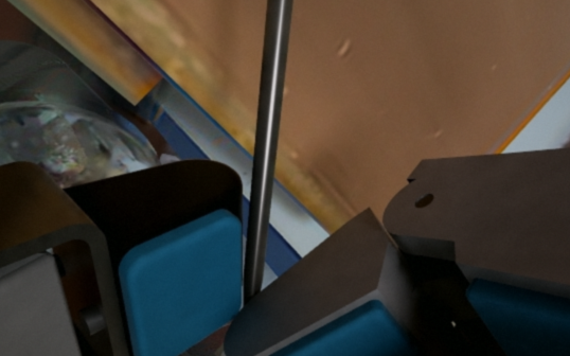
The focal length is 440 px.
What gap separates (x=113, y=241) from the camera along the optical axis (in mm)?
56

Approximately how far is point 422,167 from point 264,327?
3.5 centimetres

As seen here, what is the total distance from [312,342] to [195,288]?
1.9cm

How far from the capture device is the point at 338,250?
0.069 m

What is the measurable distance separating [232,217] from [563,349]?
1.68 inches

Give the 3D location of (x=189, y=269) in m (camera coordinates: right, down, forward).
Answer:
(-0.013, 0.013, 0.062)

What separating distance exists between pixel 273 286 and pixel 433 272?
0.026 meters

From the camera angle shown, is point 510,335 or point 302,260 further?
point 302,260

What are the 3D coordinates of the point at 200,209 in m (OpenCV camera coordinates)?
(-0.012, 0.005, 0.064)

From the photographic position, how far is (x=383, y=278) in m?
0.058

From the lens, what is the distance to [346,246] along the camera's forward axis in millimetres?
69

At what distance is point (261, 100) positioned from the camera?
0.062 metres

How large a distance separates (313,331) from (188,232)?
2.2 centimetres

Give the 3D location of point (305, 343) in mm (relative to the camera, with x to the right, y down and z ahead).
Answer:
(3, 22, 58)

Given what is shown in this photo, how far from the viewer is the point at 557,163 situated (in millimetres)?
52

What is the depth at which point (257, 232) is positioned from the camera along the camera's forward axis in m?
0.071

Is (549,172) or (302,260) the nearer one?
(549,172)

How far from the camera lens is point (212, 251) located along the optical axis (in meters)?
0.064

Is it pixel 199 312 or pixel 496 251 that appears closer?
pixel 496 251

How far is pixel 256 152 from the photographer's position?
6.6cm

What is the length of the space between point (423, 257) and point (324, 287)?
0.015 m
